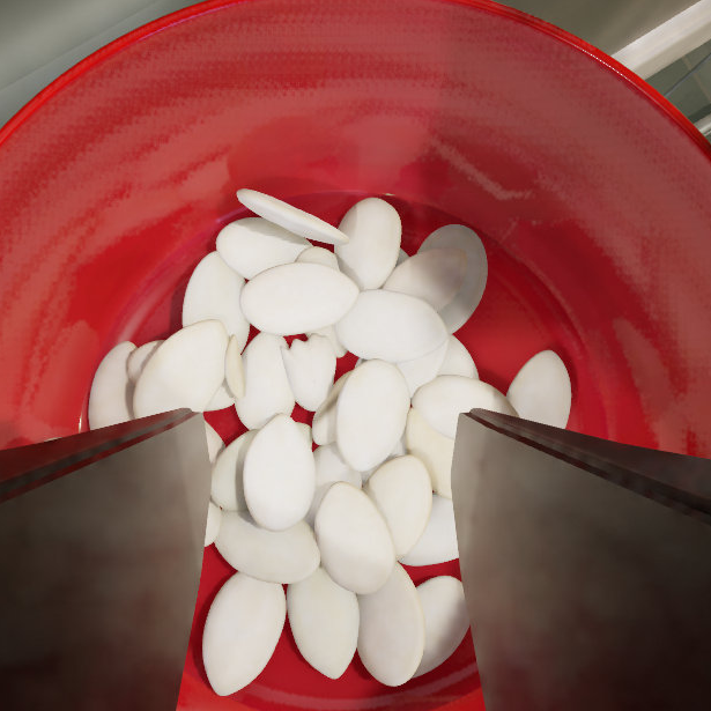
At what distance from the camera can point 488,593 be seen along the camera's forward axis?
0.09 meters

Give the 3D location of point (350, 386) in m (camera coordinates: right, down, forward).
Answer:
(-0.001, 0.005, 0.158)

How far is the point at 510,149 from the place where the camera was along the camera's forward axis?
0.15 meters

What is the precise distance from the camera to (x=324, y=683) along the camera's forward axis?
157mm

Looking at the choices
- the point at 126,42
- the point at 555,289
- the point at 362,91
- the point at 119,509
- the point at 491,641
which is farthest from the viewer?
the point at 555,289

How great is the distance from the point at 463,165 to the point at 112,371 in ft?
0.22

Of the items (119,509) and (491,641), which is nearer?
(119,509)

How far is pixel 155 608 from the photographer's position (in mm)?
79

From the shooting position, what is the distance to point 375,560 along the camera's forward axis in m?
0.15

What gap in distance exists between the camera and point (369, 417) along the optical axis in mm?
158

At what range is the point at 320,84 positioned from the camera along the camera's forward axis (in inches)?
5.60

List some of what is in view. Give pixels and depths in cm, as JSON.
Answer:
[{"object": "white seed", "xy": [354, 535], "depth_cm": 15.4}, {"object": "pumpkin seed", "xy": [243, 639], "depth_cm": 15.4}]

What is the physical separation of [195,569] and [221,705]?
2.52 inches

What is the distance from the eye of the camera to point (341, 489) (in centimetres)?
15.5

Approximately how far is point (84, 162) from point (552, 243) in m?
0.07

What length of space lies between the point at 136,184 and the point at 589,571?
4.25 inches

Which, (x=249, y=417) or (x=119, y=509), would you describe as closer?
(x=119, y=509)

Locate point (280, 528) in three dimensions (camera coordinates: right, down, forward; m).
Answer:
(-0.012, 0.029, 0.156)
